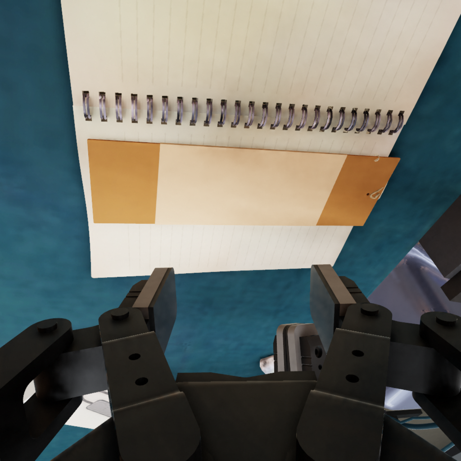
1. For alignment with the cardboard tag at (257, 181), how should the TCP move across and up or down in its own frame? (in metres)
0.012 to the right, then 0.024 up
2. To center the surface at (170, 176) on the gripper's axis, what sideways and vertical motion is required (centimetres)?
4.7 to the left, then 2.9 up
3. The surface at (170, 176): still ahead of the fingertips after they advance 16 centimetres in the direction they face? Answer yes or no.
No.
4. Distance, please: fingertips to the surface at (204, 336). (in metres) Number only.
0.286
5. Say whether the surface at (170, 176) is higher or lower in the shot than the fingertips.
Higher.
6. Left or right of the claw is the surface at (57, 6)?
left
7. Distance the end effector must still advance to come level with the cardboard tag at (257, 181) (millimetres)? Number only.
132
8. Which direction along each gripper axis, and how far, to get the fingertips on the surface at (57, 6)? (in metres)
0.089 to the left, then 0.117 up, then 0.067 forward
